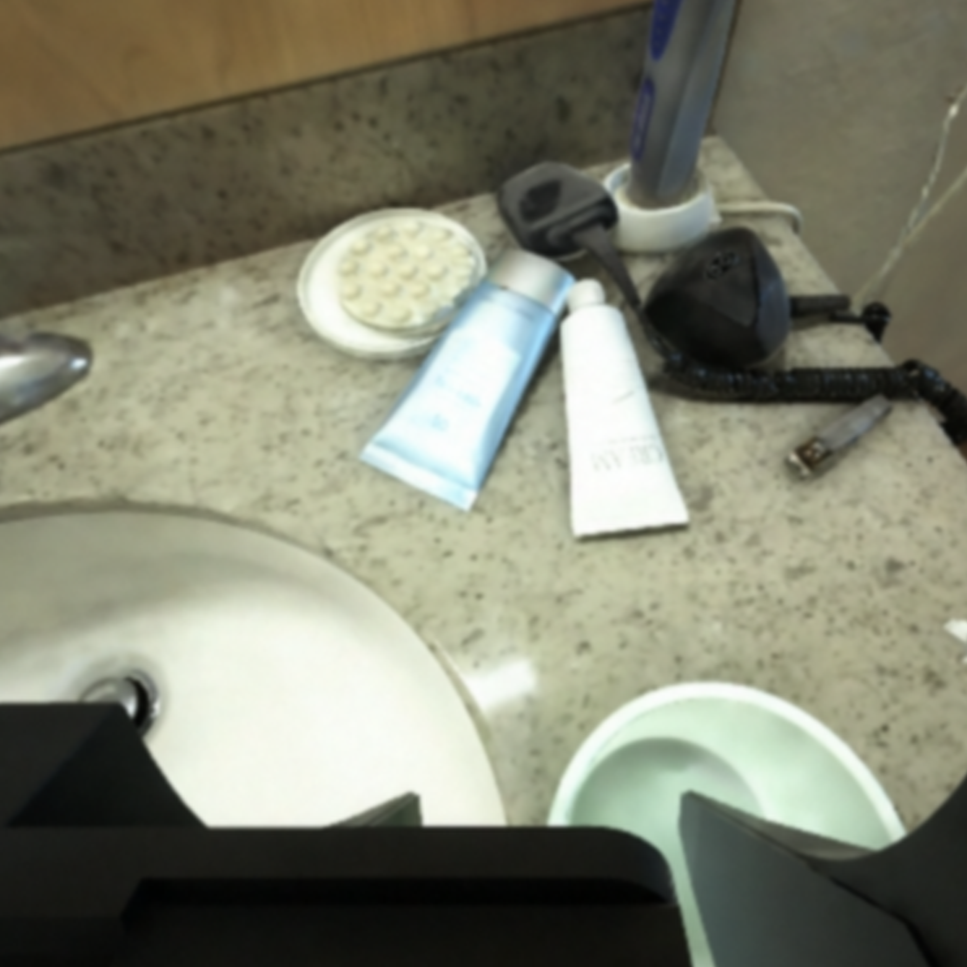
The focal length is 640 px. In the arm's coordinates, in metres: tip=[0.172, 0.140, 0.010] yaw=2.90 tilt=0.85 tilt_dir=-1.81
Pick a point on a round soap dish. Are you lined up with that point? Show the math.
Round soap dish: at (329, 321)
Going straight down, the gripper lands at: (548, 801)
Error right in the image ≈ -0.099 m
Error up in the image ≈ 0.197 m
Image right, in the arm's axes = (cos(yaw), sin(yaw)) = (cos(2.90), sin(2.90)) = (-0.971, 0.239)
Image up, in the arm's axes = (-sin(yaw), cos(yaw)) = (-0.239, -0.971)
Move = error right · image right + error up · image up = -0.099 · (-0.971, 0.239) + 0.197 · (-0.239, -0.971) = (0.049, -0.215) m
Goal = tip + move = (0.172, 0.140) + (0.049, -0.215) = (0.221, -0.075) m
Distance to move = √(0.049² + (-0.215)²) = 0.221 m
Lined up (within 0.02 m)? 0.221 ≥ 0.02, so no
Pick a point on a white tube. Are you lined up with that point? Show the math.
White tube: at (606, 436)
Going straight down, the gripper lands at: (548, 801)
Error right in the image ≈ 0.025 m
Error up in the image ≈ 0.129 m
Image right, in the arm's axes = (cos(yaw), sin(yaw)) = (cos(2.90), sin(2.90)) = (-0.971, 0.239)
Image up, in the arm's axes = (-sin(yaw), cos(yaw)) = (-0.239, -0.971)
Move = error right · image right + error up · image up = 0.025 · (-0.971, 0.239) + 0.129 · (-0.239, -0.971) = (-0.055, -0.119) m
Goal = tip + move = (0.172, 0.140) + (-0.055, -0.119) = (0.117, 0.021) m
Distance to move = √((-0.055)² + (-0.119)²) = 0.131 m
Lined up (within 0.02 m)? 0.131 ≥ 0.02, so no
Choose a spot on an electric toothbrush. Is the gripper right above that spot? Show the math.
Electric toothbrush: at (686, 32)
Going straight down, the gripper lands at: (548, 801)
Error right in the image ≈ 0.056 m
Error up in the image ≈ 0.254 m
Image right, in the arm's axes = (cos(yaw), sin(yaw)) = (cos(2.90), sin(2.90)) = (-0.971, 0.239)
Image up, in the arm's axes = (-sin(yaw), cos(yaw)) = (-0.239, -0.971)
Move = error right · image right + error up · image up = 0.056 · (-0.971, 0.239) + 0.254 · (-0.239, -0.971) = (-0.115, -0.233) m
Goal = tip + move = (0.172, 0.140) + (-0.115, -0.233) = (0.057, -0.093) m
Distance to move = √((-0.115)² + (-0.233)²) = 0.260 m
Lined up (within 0.02 m)? 0.260 ≥ 0.02, so no
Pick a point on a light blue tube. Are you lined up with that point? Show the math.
Light blue tube: at (436, 420)
Going straight down, the gripper lands at: (548, 801)
Error right in the image ≈ -0.045 m
Error up in the image ≈ 0.142 m
Image right, in the arm's axes = (cos(yaw), sin(yaw)) = (cos(2.90), sin(2.90)) = (-0.971, 0.239)
Image up, in the arm's axes = (-sin(yaw), cos(yaw)) = (-0.239, -0.971)
Move = error right · image right + error up · image up = -0.045 · (-0.971, 0.239) + 0.142 · (-0.239, -0.971) = (0.010, -0.149) m
Goal = tip + move = (0.172, 0.140) + (0.010, -0.149) = (0.182, -0.009) m
Distance to move = √(0.010² + (-0.149)²) = 0.149 m
Lined up (within 0.02 m)? 0.149 ≥ 0.02, so no
